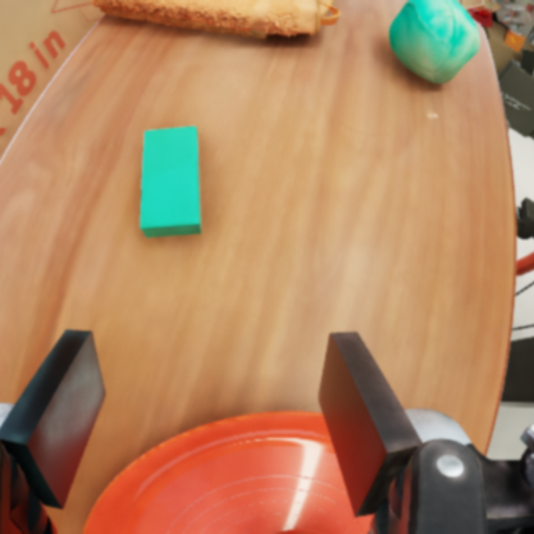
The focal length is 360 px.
> You're trying to reach the green block at (174, 193). Move left or right?
(a) left
(b) right
a
> Give the two-axis move, ignoring depth, that centers the gripper on the spot at pixel (390, 78).
(a) 12.2 centimeters to the right and 10.1 centimeters up
(b) 12.2 centimeters to the right and 10.1 centimeters down
(c) 12.2 centimeters to the left and 10.1 centimeters down
(d) 12.2 centimeters to the left and 10.1 centimeters up
a
> Compute the lateral displacement of the green ball at (442, 39) from the center of the fingertips.
(a) 14.2 centimeters to the left
(b) 14.2 centimeters to the right
b
> Work out how much the end effector should move sideways and vertically to point at the spot at pixel (462, 412).
(a) 13.3 centimeters to the left and 7.7 centimeters down
(b) 13.3 centimeters to the right and 7.7 centimeters down
(c) 13.3 centimeters to the left and 7.7 centimeters up
(d) 13.3 centimeters to the right and 7.7 centimeters up
b
> By how much should the gripper move forward to bring its tips level with the green ball at (442, 39)?
(a) 51.2 centimeters
(b) 13.3 centimeters
(c) 100.6 centimeters
(d) 26.1 centimeters
b
